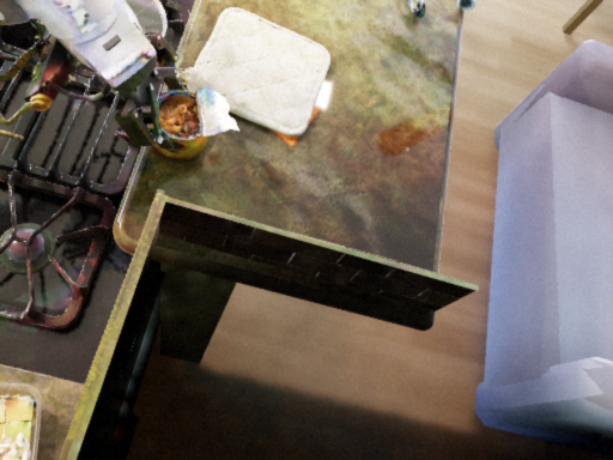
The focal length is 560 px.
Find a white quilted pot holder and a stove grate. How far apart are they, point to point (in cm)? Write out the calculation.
White quilted pot holder: at (255, 53), depth ~ 92.9 cm
Stove grate: at (110, 192), depth ~ 93.9 cm
Difference in the image plane ~ 33.6 cm
Depth difference = 93.9 - 92.9 = 1.0 cm
Distance = sqrt(difference in the image plane**2 + depth difference**2) = sqrt(33.6**2 + 1.0**2) = 33.6 cm
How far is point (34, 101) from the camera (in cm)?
65.8
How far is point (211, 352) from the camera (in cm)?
181.2
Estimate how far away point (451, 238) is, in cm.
218.8
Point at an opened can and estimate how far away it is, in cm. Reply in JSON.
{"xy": [216, 107], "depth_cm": 80.2}
